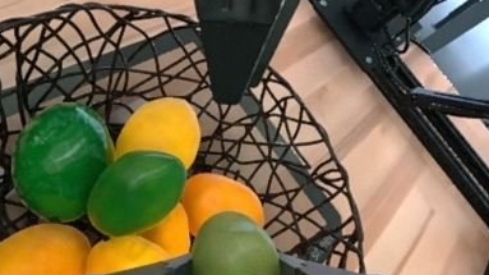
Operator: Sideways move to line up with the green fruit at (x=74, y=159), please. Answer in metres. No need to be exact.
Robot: 0.11 metres left
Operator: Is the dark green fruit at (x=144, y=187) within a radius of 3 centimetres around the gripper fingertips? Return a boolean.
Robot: False
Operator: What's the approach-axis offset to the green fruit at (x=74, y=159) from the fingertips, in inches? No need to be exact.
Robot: ~3 inches
